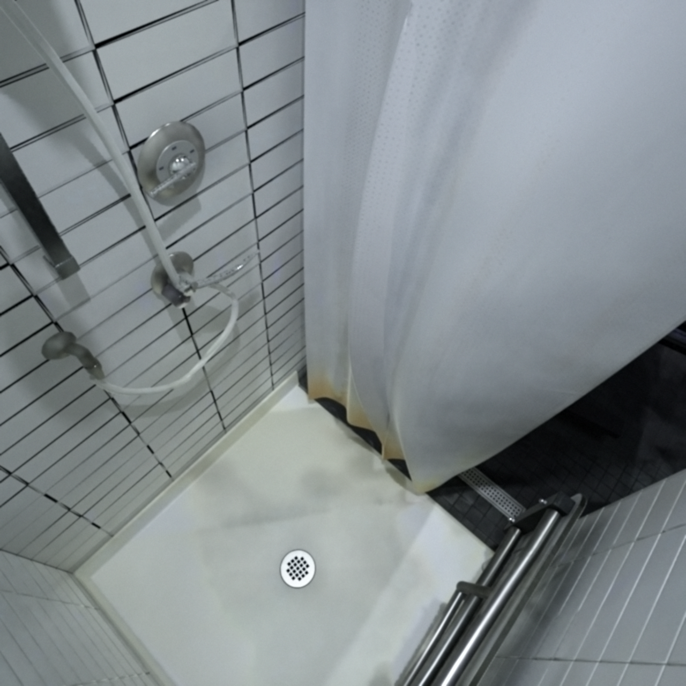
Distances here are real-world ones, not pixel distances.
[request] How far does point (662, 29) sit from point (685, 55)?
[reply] 1.2 inches
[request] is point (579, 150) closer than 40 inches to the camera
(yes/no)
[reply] yes
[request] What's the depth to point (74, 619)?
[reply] 45.9 inches
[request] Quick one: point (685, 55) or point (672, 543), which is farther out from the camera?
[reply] point (672, 543)
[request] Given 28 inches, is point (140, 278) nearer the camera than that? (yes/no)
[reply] no
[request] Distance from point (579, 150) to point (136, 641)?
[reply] 64.4 inches
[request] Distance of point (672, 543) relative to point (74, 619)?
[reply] 49.4 inches
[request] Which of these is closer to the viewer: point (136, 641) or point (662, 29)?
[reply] point (662, 29)
